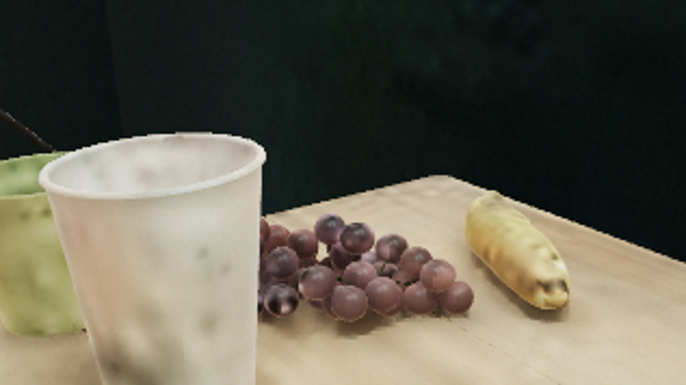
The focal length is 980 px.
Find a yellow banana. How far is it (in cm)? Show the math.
Position in the image: (492, 236)
Edge pixels: (497, 274), (540, 231)
Size in pixels = √((540 - 497)² + (274 - 231)²) = 61 px
Actual size ≈ 3.2 cm
Depth = focal length × actual size / size in pixels = 980 × 3.2 / 61 = 51.4 cm
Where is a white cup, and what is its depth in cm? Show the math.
Position in the image: (163, 319)
Edge pixels: (73, 287), (257, 287)
Size in pixels = 257 - 73 = 184 px
Actual size ≈ 7.0 cm
Depth = focal length × actual size / size in pixels = 980 × 7.0 / 184 = 37.3 cm
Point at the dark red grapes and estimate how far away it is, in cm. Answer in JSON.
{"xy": [282, 262], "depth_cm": 50.1}
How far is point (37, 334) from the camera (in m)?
0.489
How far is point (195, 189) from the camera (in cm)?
35.7
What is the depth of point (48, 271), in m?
0.476
